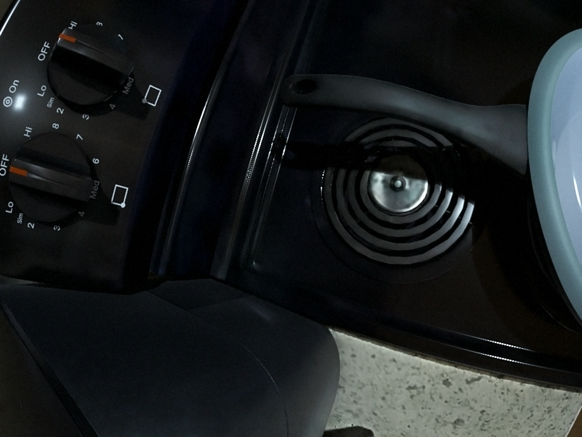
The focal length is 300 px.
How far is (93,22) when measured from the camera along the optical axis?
0.448ft

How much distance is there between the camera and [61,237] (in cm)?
15.4

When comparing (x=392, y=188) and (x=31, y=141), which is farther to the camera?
(x=392, y=188)

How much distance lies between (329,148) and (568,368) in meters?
0.328

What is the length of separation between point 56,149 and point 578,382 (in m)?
0.443

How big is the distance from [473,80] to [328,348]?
0.318 m

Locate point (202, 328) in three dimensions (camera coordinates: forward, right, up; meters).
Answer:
(0.202, -0.064, -0.079)

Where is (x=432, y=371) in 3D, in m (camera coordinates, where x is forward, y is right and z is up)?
(0.279, 0.155, -0.168)

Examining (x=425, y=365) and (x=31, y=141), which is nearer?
(x=31, y=141)

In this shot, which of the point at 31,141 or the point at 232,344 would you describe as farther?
the point at 232,344

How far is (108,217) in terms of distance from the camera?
0.580 feet

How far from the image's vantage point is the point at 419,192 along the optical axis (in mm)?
255

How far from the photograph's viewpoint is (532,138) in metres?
0.161

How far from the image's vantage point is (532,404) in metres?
0.219

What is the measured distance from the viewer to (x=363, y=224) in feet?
1.025

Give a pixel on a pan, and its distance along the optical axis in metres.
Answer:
(479, 130), 0.178 metres

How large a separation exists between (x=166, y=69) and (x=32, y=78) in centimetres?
9.5

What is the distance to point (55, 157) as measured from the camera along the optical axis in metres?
0.134
